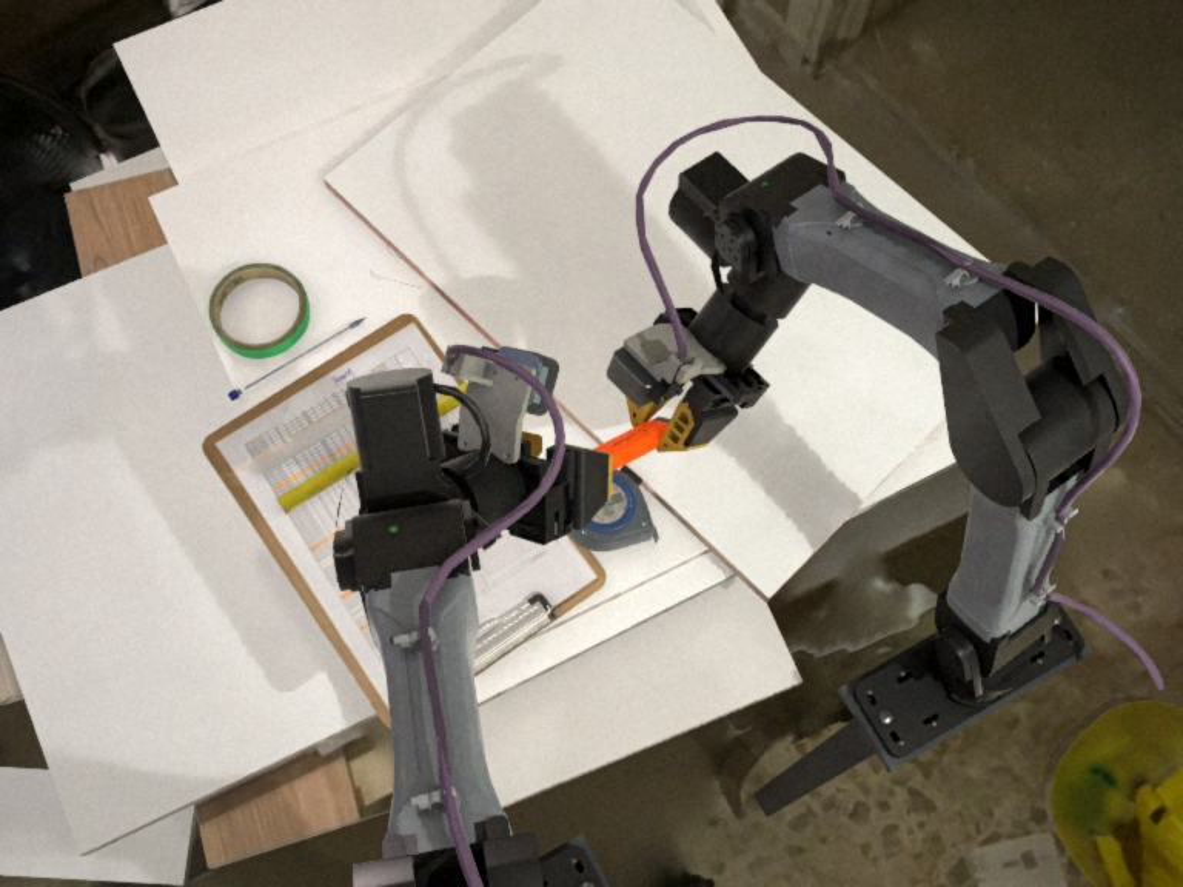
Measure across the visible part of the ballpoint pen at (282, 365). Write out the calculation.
True size ≈ 14.4 cm
Edges: (229, 397), (365, 317)
Size in the image = √((365 − 229)² + (397 − 317)²) = 158 px
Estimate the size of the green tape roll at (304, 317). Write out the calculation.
True size ≈ 9.2 cm
Edges: (209, 311), (309, 311)
Size in the image = 309 − 209 = 100 px
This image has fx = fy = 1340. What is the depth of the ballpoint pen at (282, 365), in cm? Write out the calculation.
Distance = focal length × true size / size in the image = 1340 × 14.4 / 158 = 122.1 cm
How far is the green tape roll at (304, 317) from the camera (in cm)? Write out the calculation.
Distance = focal length × true size / size in the image = 1340 × 9.2 / 100 = 123.3 cm
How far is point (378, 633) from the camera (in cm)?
75.9
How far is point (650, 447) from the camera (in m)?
1.092
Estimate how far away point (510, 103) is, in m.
1.316
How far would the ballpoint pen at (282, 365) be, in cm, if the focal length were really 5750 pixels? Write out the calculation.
Distance = focal length × true size / size in the image = 5750 × 14.4 / 158 = 524.1 cm
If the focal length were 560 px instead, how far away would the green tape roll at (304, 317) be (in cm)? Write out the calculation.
Distance = focal length × true size / size in the image = 560 × 9.2 / 100 = 51.5 cm
